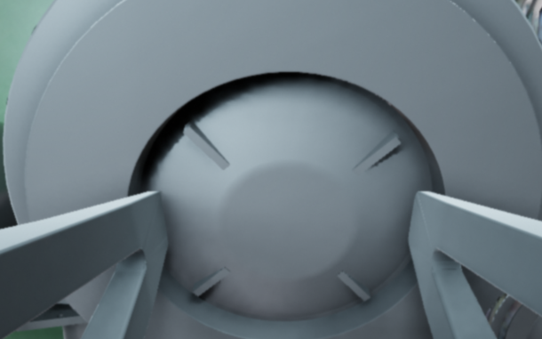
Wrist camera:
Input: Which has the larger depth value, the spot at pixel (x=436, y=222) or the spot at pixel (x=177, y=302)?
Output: It's the spot at pixel (x=177, y=302).
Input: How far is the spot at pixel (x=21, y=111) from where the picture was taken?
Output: The camera is 8.2 cm from the spot at pixel (x=21, y=111).
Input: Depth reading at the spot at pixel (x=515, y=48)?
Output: The camera is 7.5 cm from the spot at pixel (x=515, y=48).
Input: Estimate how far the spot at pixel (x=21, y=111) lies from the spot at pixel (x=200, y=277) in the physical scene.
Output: Roughly 5.4 cm.
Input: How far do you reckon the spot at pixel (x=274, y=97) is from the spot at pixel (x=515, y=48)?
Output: My estimate is 4.9 cm.
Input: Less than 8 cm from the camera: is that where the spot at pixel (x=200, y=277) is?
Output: no
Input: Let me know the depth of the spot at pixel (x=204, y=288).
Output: 9.8 cm or so.
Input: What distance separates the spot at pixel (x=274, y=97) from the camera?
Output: 8.0 cm.
